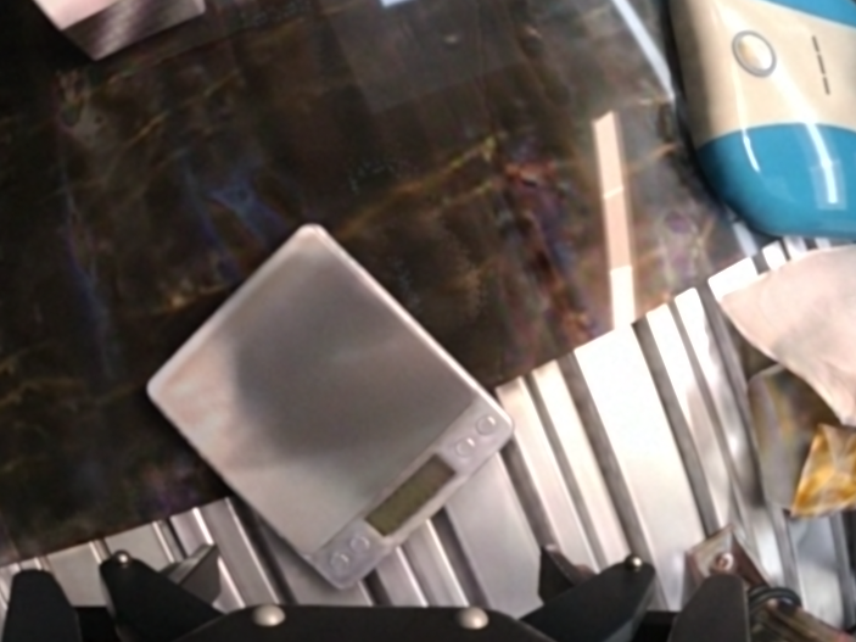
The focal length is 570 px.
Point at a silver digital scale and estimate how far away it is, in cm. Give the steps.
Location: (367, 458)
Endpoints: (222, 304), (433, 514)
Span in the image = sqrt((433 - 222)^2 + (514 - 304)^2) = 298 px
Physical span ≈ 12.4 cm
Depth = focal length * physical span / span in the image = 570 * 12.4 / 298 = 23.7 cm
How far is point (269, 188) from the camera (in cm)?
25.1
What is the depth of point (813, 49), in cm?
22.4
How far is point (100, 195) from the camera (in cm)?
25.0
